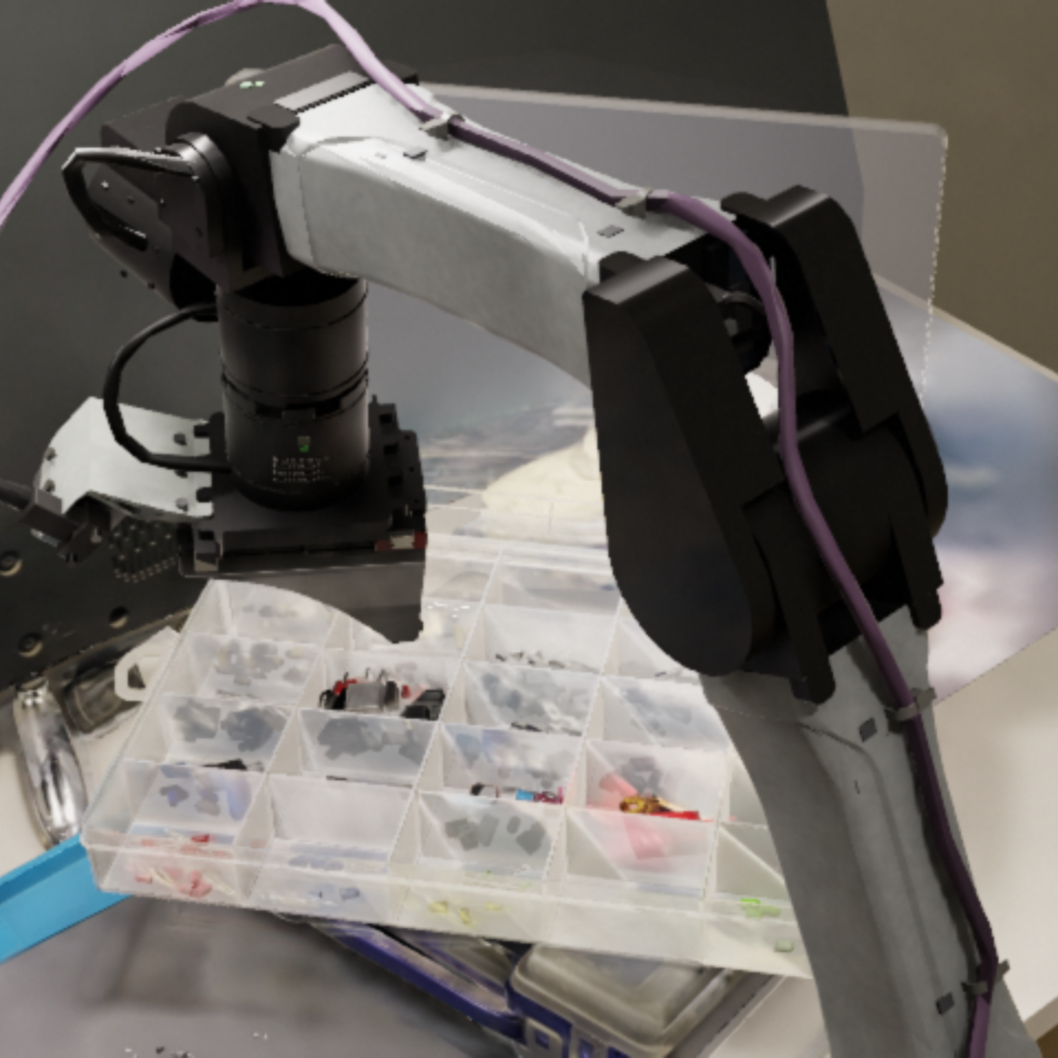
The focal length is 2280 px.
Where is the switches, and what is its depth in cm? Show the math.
Pixel: (386, 697)
Edges: (324, 691), (398, 691)
Size in pixels = 398 − 324 = 74 px
Real size ≈ 3.6 cm
Depth = focal length × real size / size in pixels = 2280 × 3.6 / 74 = 110.9 cm
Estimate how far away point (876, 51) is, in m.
2.115
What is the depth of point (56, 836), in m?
1.115
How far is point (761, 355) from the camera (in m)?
0.727
